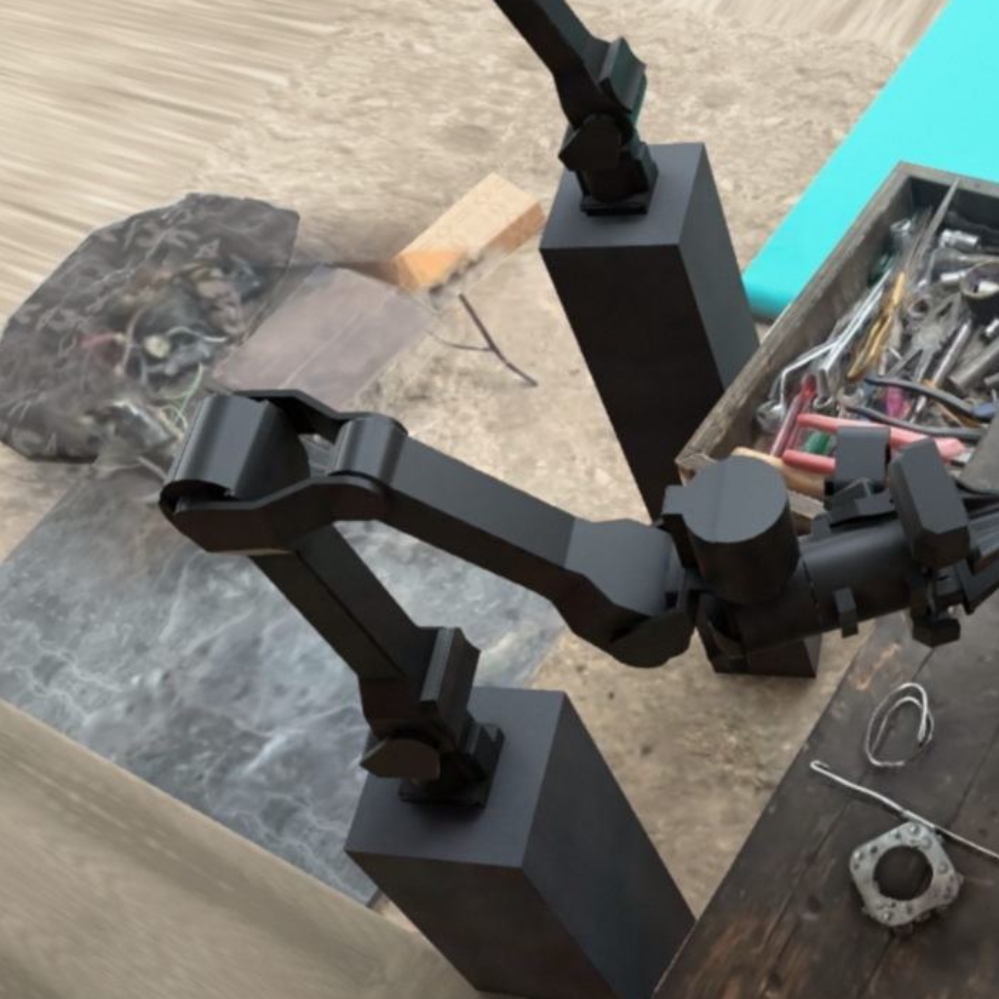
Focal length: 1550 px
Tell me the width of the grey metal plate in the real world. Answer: About 0.06 metres across.
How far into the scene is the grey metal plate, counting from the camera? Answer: About 1.02 metres.
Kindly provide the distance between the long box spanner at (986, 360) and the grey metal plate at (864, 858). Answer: Just about 0.52 metres.
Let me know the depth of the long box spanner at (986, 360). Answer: Somewhere near 1.38 metres.
